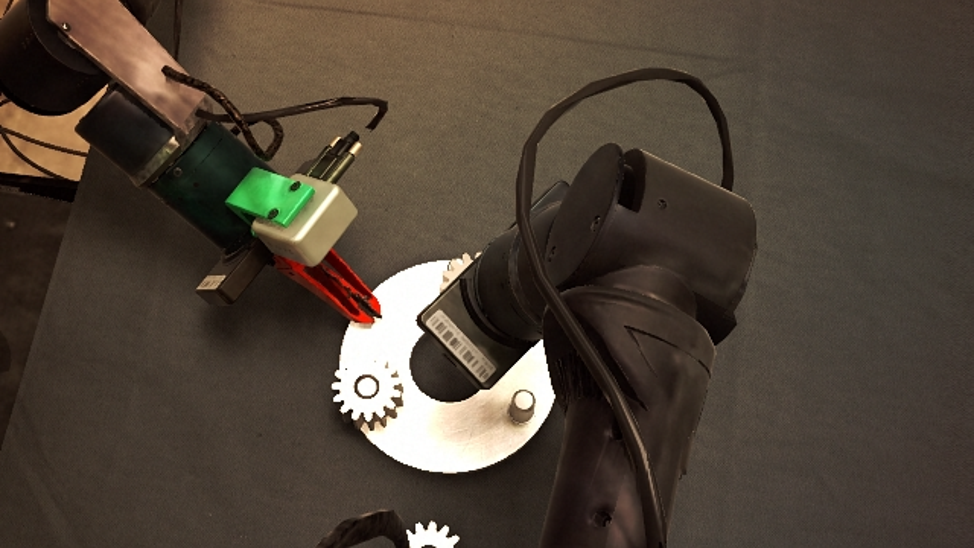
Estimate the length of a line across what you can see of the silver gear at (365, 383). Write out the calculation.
Physical size ~ 4.4 cm
Endpoints: (358, 353), (375, 422)
Size in pixels = sqrt((375 - 358)**2 + (422 - 353)**2) = 71 px
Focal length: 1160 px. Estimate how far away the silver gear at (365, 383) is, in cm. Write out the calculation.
Depth = focal length * physical size / size in pixels = 1160 * 4.4 / 71 = 71.9 cm
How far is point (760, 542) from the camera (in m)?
0.698
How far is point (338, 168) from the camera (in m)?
0.636
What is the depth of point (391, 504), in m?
0.702
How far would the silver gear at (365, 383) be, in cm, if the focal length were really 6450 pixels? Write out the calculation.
Depth = focal length * physical size / size in pixels = 6450 * 4.4 / 71 = 399.7 cm
